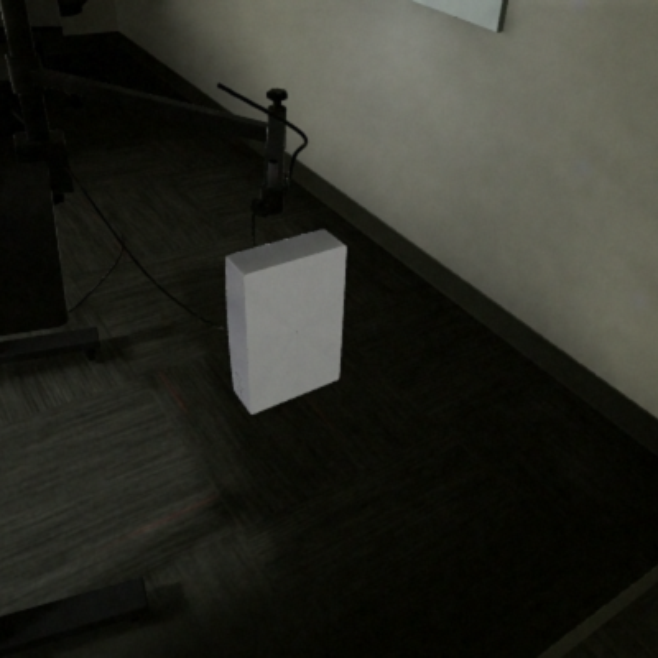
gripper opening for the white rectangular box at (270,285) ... 7.9 centimetres.
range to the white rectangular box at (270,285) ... 43.9 centimetres.
